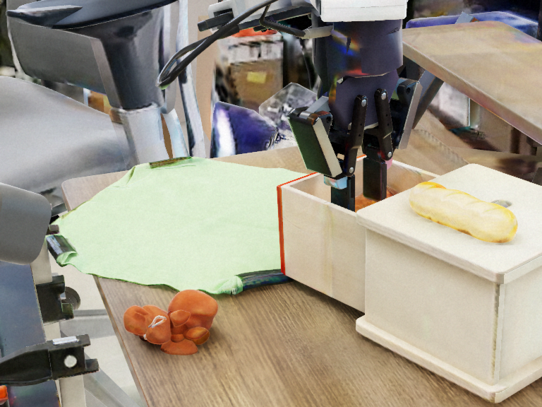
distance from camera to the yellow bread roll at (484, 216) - 86 cm.
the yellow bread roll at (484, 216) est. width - 3 cm.
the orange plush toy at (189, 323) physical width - 4 cm.
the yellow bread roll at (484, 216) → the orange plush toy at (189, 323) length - 26 cm.
